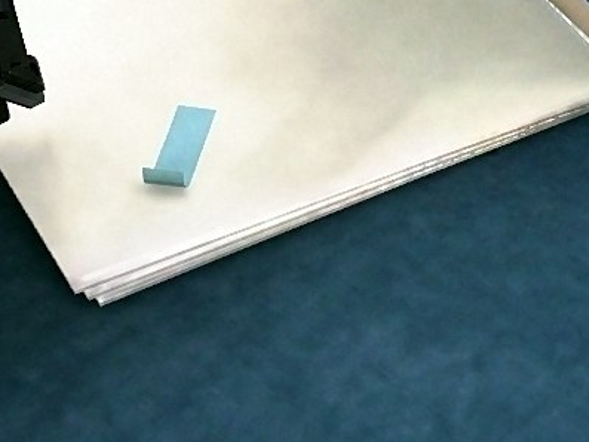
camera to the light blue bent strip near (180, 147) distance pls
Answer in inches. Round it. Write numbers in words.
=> Thirty-four inches.
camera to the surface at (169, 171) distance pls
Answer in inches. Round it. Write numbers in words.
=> Thirty-three inches.
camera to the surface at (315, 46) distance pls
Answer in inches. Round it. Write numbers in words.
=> Thirty-seven inches.
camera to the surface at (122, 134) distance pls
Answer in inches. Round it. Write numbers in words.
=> Thirty-five inches.
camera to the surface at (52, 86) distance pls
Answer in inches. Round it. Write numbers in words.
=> Thirty-six inches.
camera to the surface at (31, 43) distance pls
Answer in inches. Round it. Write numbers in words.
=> Thirty-seven inches.
